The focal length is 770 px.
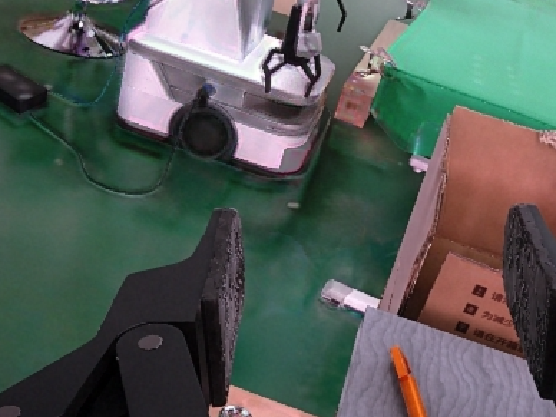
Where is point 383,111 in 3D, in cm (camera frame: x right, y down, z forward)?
(20.6, -19.0, 149.1)

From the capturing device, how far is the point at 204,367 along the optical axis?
129mm

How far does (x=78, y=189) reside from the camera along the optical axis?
2.076 metres

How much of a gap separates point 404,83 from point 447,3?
2.258 feet

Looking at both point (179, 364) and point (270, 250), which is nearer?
point (179, 364)

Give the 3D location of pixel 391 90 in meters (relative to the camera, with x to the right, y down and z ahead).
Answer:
(0.218, -0.225, 1.461)

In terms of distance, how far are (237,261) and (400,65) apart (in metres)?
1.370

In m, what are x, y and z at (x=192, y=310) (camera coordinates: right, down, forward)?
(-0.013, 0.016, 0.124)

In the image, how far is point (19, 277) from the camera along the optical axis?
1.730 metres

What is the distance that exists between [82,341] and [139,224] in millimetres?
465

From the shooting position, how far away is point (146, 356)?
11.4 cm

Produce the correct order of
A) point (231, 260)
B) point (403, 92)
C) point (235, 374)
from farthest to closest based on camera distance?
point (235, 374), point (403, 92), point (231, 260)

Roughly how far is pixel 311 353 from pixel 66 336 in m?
0.523

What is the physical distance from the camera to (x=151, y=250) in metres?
1.926

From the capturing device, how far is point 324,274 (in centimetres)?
201.1

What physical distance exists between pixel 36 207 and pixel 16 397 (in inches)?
76.51

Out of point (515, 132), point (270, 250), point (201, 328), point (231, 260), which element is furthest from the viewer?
point (270, 250)

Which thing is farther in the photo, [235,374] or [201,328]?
[235,374]

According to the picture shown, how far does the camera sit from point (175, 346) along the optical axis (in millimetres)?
115

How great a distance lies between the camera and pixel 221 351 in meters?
0.131

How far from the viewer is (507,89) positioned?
1.517m

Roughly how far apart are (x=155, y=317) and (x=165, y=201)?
6.652 ft
